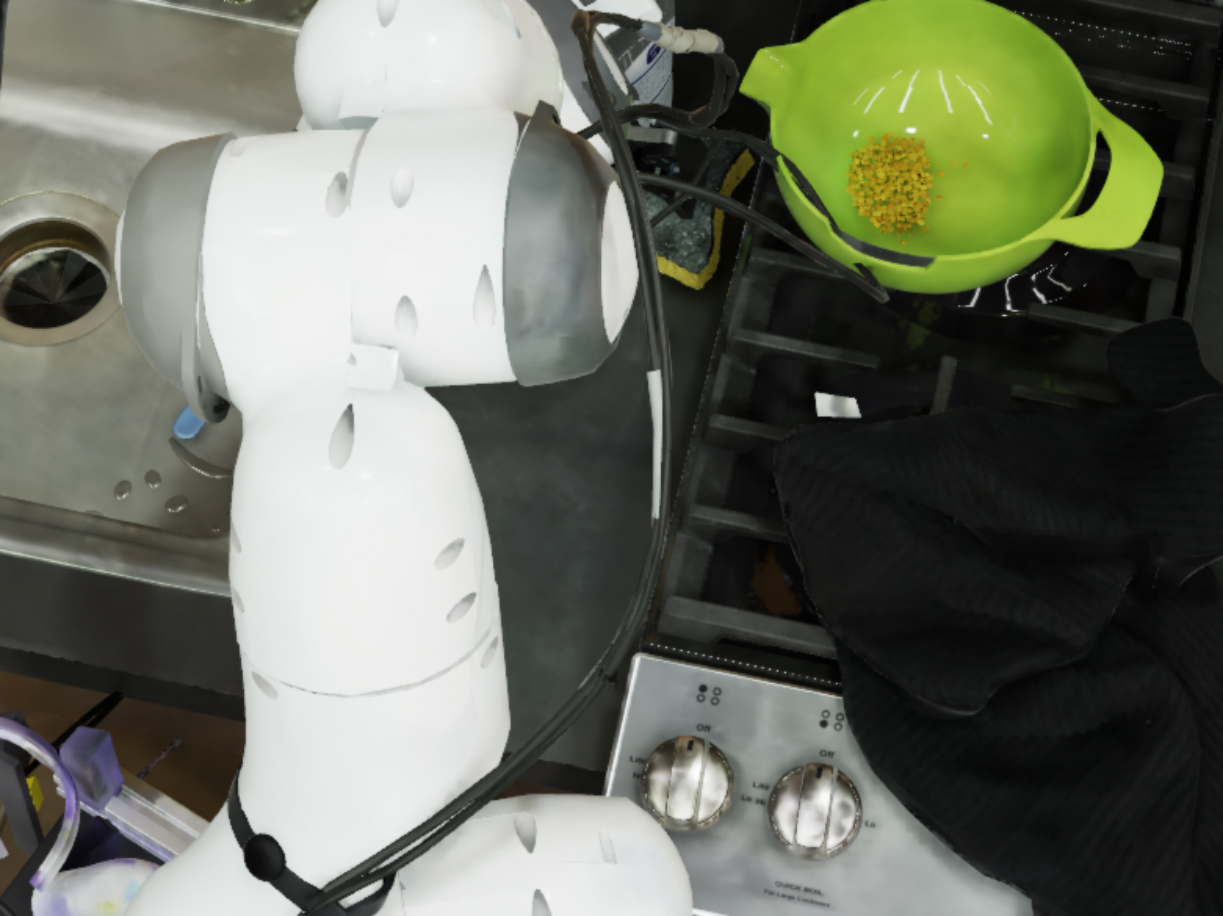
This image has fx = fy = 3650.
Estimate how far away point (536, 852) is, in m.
1.60
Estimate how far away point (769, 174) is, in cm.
219.7
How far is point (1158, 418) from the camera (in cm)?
199.3
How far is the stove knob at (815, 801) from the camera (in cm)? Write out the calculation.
Actual size: about 5.4 cm
Opposite edges: (815, 762), (815, 861)
Apparent size = 861 - 762 = 99 px
Depth = focal length * actual size / apparent size = 3650 * 5.4 / 99 = 199.1 cm
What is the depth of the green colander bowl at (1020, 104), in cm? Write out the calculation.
Actual size: about 19.2 cm
Opposite edges: (789, 209), (1088, 87)
Apparent size = sqrt((1088 - 789)^2 + (209 - 87)^2) = 323 px
Depth = focal length * actual size / apparent size = 3650 * 19.2 / 323 = 217.0 cm
